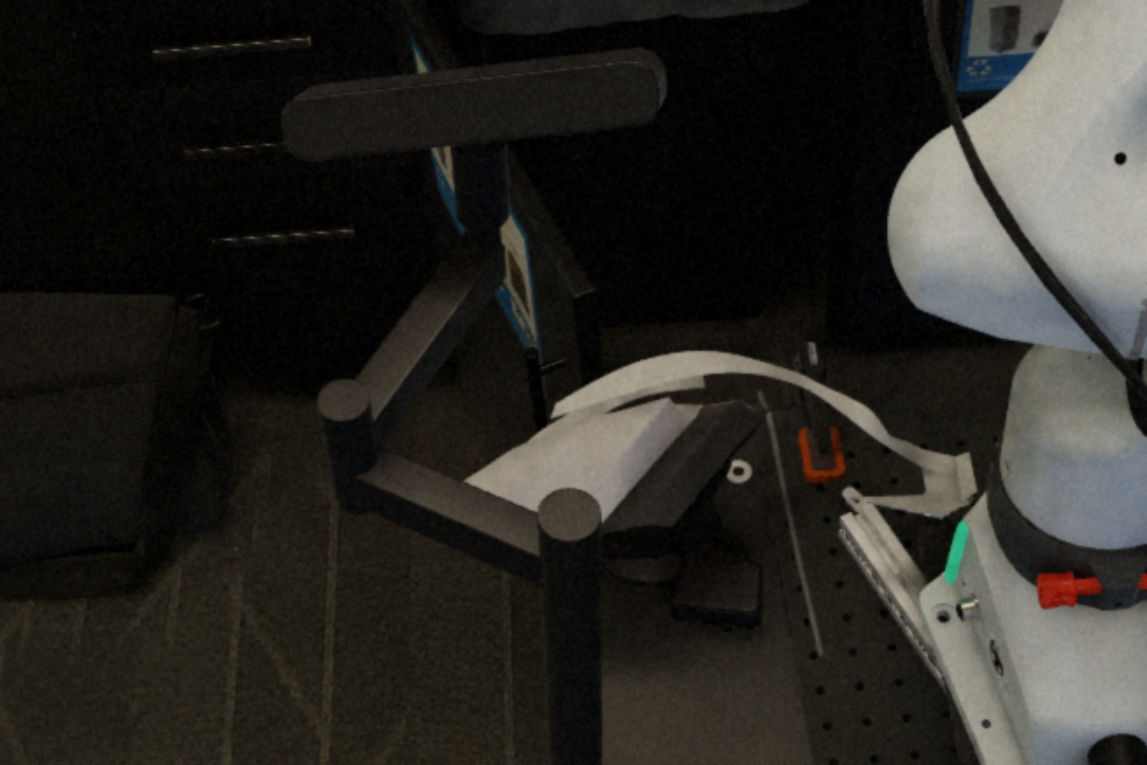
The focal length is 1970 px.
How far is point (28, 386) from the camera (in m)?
2.19
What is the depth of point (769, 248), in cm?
231.3
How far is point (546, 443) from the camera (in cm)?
126.0
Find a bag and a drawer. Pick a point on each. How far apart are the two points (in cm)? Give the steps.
Bag: at (123, 423), depth: about 220.8 cm
Drawer: at (134, 57), depth: about 195.9 cm
Difference across the image: about 37.8 cm
Depth difference = 220.8 - 195.9 = 24.9 cm
Total distance = sqrt(difference across the image^2 + depth difference^2) = sqrt(37.8^2 + 24.9^2) = 45.3 cm
